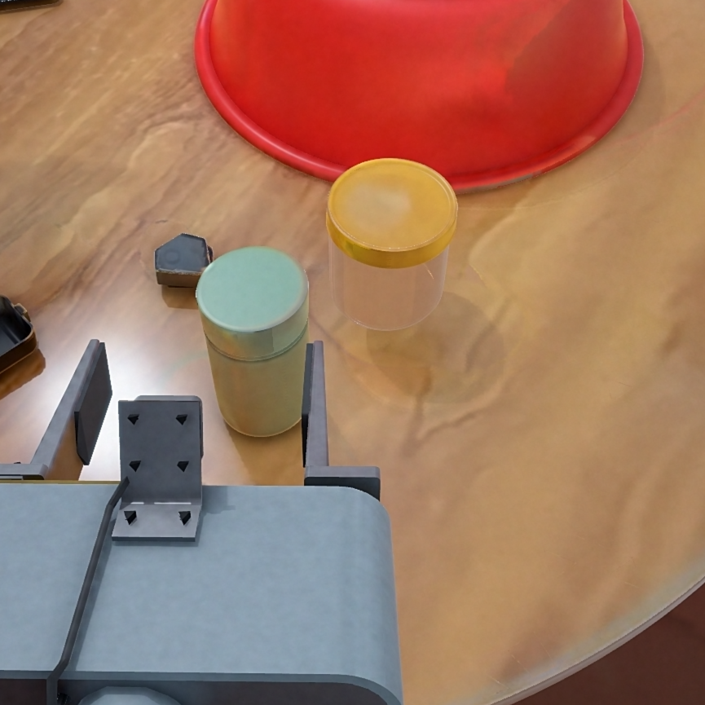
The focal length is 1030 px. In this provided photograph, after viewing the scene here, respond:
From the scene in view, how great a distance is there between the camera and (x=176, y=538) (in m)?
0.330

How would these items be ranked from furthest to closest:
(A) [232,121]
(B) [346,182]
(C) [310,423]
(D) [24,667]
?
(A) [232,121] → (B) [346,182] → (C) [310,423] → (D) [24,667]

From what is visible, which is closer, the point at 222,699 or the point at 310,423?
the point at 222,699

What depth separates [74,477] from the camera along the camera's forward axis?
1.336 feet

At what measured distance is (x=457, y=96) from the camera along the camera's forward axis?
0.765 m

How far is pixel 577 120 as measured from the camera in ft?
2.717

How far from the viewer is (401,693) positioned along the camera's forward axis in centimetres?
29.9

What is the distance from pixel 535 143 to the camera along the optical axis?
812mm

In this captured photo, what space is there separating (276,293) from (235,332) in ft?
0.116

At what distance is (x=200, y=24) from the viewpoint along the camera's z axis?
913 mm

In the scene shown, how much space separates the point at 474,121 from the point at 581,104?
4.05 inches

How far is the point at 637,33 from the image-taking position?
908mm

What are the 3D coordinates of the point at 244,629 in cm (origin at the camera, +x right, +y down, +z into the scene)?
(-3.2, 8.2, 30.1)

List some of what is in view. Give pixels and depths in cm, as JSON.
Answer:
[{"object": "jar", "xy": [407, 291], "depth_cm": 68.6}]

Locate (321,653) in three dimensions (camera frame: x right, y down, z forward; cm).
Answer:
(-0.9, 8.6, 29.4)

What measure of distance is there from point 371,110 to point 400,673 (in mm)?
546

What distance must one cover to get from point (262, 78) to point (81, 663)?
1.991 feet

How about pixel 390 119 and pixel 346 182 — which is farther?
pixel 390 119
